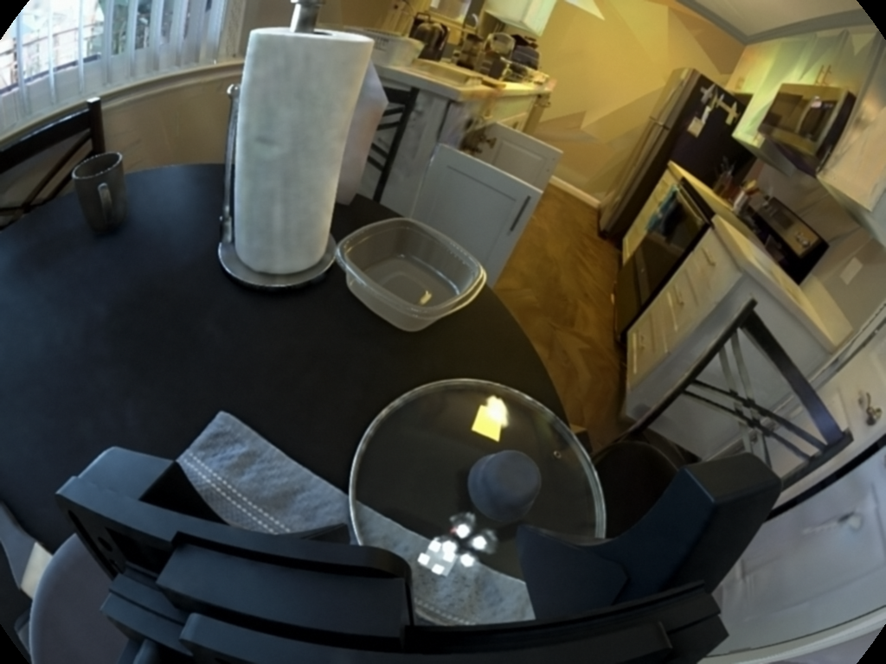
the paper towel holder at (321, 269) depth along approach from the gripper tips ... 0.347 metres
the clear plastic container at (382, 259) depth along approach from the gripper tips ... 0.421 metres
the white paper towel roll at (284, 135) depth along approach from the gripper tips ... 0.231 metres
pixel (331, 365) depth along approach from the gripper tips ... 0.241 metres
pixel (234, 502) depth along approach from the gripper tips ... 0.082 metres
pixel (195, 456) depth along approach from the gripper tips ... 0.103 metres
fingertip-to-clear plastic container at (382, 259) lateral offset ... Left: 0.077 metres
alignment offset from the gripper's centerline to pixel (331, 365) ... Left: 0.111 metres; down: 0.027 metres
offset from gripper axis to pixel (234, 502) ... Left: 0.165 metres; down: 0.083 metres
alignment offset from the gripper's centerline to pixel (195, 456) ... Left: 0.209 metres; down: 0.056 metres
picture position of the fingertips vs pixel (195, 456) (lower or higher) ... Lower
